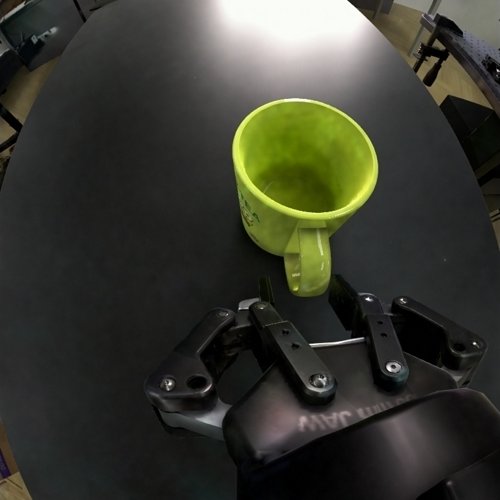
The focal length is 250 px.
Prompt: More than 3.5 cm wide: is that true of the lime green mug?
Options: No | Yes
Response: Yes

